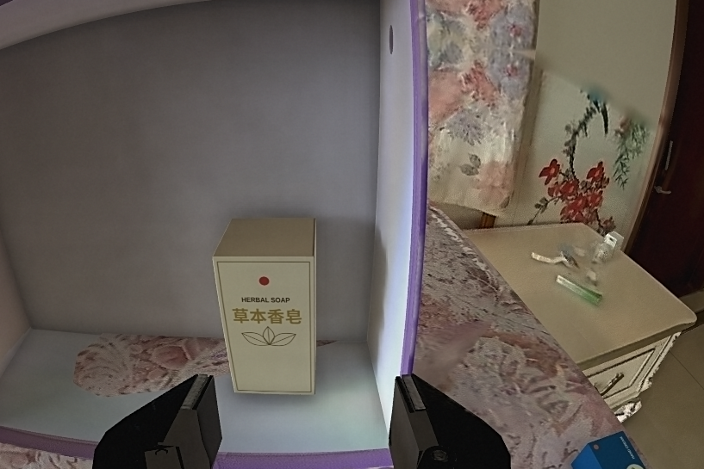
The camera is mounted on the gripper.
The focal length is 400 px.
For the fingertips to meet the cream carton @ (259, 287), what sideways, vertical and forward/back shift is required?
left: 2.5 centimetres, up: 1.8 centimetres, forward: 8.0 centimetres

Does the spot at (44, 224) lie on the left-hand or right-hand side of the gripper?
left

alignment move for the spot at (275, 431)?
left: 2.1 centimetres, down: 7.2 centimetres

How much approach distance remains between the fingertips and the spot at (44, 224)?
13.9 centimetres

What distance along the pointing axis separates the jaws from the spot at (275, 431)?
7.9 centimetres

For alignment with the spot at (44, 224), how much vertical motion in the tool frame does the gripper need?
up: 4.8 centimetres

